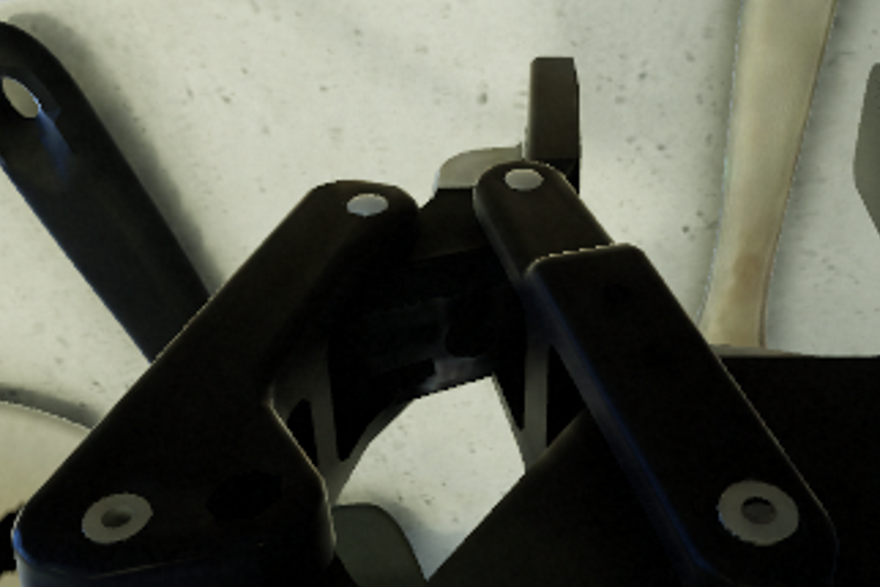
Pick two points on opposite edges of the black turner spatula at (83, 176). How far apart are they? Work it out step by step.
Real size: about 2.6 cm
Edge pixels: (33, 210), (122, 151)
Apparent size = sqrt((122 - 33)^2 + (210 - 151)^2) = 107 px
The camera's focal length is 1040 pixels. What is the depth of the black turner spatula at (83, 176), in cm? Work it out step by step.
Distance = focal length * real size / apparent size = 1040 * 2.6 / 107 = 25.3 cm
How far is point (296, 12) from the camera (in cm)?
26.6
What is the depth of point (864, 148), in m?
0.17
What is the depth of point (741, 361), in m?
0.10
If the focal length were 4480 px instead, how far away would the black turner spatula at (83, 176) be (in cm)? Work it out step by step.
Distance = focal length * real size / apparent size = 4480 * 2.6 / 107 = 108.9 cm
